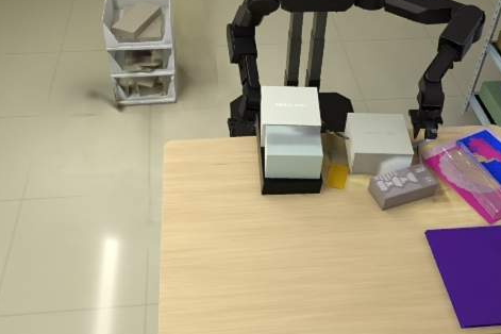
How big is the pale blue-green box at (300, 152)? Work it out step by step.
Real span ≈ 17.3 cm
Edge pixels: (264, 152), (322, 152)
Span in the image = 322 - 264 = 58 px
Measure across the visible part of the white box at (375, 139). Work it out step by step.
Real span ≈ 20.7 cm
Edge pixels: (346, 148), (407, 131)
Span in the image = √((407 - 346)² + (148 - 131)²) = 63 px
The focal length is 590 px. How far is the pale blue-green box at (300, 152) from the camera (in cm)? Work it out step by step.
Depth = focal length · real span / span in the image = 590 · 17.3 / 58 = 176.0 cm
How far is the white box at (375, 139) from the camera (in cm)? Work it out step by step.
Depth = focal length · real span / span in the image = 590 · 20.7 / 63 = 193.9 cm
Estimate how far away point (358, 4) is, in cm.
212.8
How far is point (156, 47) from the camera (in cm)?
301.6
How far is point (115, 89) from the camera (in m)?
3.18
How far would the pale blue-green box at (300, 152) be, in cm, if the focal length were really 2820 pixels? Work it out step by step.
Depth = focal length · real span / span in the image = 2820 · 17.3 / 58 = 841.1 cm
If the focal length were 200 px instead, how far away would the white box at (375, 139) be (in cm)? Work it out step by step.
Depth = focal length · real span / span in the image = 200 · 20.7 / 63 = 65.7 cm
